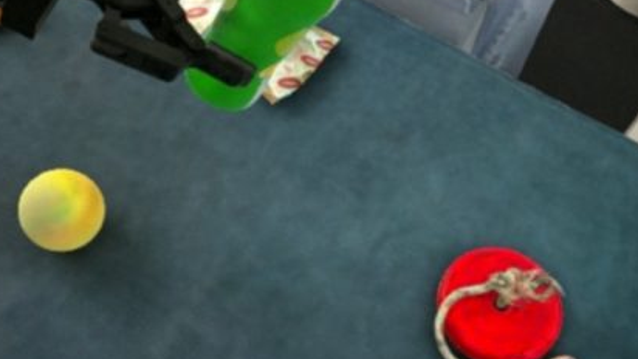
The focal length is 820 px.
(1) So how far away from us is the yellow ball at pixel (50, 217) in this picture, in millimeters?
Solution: 609 mm
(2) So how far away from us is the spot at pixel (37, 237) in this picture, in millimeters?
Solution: 618 mm
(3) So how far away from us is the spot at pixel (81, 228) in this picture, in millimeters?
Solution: 620 mm
